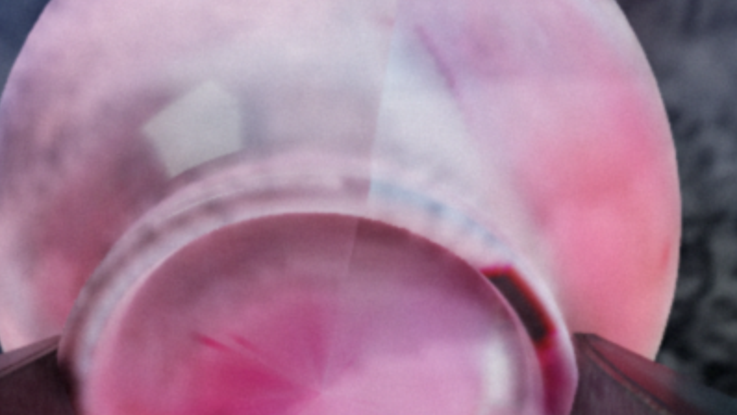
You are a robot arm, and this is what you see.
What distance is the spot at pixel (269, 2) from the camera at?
Its depth is about 7.6 cm.
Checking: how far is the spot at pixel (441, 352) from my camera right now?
About 7.9 cm from the camera.
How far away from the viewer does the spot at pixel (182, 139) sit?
Approximately 7.4 cm.
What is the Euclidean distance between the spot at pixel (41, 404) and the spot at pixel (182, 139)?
About 2.9 cm apart.
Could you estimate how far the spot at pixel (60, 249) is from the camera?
About 8.0 cm from the camera.
